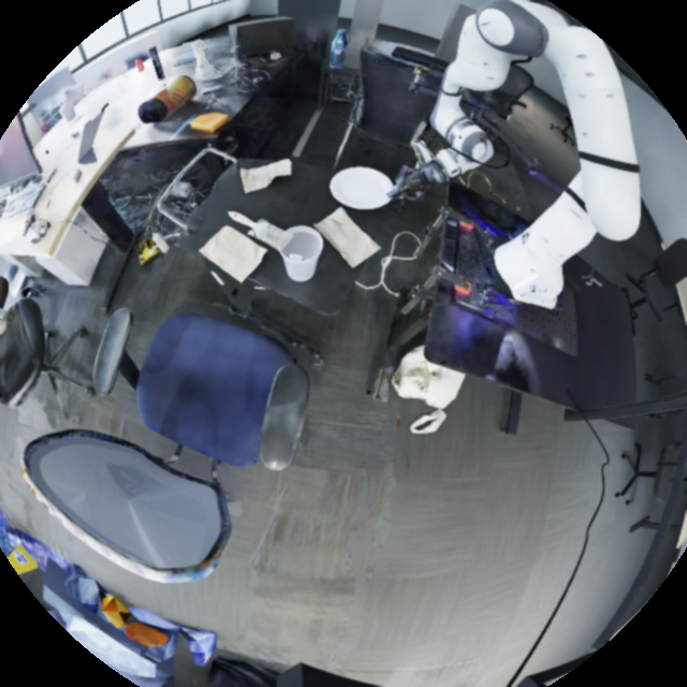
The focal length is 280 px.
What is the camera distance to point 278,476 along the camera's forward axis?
1152mm

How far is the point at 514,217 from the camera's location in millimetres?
724

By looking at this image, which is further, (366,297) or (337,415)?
(366,297)

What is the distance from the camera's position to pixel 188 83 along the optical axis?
924mm

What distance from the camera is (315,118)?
1.85 m

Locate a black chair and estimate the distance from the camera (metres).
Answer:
[33,355], 0.639 metres

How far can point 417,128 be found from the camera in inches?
44.92

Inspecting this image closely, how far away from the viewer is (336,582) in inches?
40.54

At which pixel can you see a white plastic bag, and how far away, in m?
[413,377], 1.246 m

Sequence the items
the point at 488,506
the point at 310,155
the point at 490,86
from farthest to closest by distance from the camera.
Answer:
the point at 310,155, the point at 488,506, the point at 490,86

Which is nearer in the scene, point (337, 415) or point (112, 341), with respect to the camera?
point (112, 341)

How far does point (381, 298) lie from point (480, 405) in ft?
2.65

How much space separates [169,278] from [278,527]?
1.44 metres

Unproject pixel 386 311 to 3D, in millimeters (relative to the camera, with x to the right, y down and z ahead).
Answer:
(230, -167, 1436)

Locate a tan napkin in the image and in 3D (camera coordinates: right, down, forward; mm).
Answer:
(339, 236), at (-10, -278, 681)

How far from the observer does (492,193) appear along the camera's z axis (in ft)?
6.18

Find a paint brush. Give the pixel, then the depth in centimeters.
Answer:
(264, 232), 64.4 centimeters

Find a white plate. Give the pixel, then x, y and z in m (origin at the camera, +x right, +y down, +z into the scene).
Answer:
(362, 188), at (0.056, -0.463, 0.732)

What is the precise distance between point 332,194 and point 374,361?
33.14 inches

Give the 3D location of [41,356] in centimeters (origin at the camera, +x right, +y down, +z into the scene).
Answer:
(-132.9, 5.9, 67.9)

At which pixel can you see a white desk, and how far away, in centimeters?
[84, 194], 61.8 centimeters

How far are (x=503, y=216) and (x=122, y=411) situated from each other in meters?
1.89

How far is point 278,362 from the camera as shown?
0.83 meters
